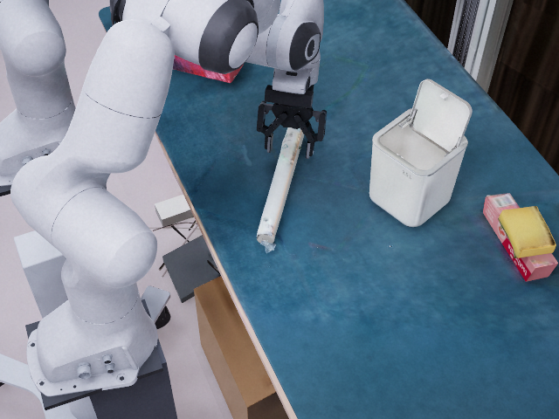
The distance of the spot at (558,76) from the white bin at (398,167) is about 0.68 m.
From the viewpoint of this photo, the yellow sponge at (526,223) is 1.53 m away.
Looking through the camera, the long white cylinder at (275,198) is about 1.62 m away.
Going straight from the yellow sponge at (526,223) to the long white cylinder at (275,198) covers 0.47 m.
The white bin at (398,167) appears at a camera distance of 1.52 m.
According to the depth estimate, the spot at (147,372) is 1.40 m from the camera.
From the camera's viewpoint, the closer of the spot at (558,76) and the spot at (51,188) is the spot at (51,188).
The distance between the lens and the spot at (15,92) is 1.57 m.
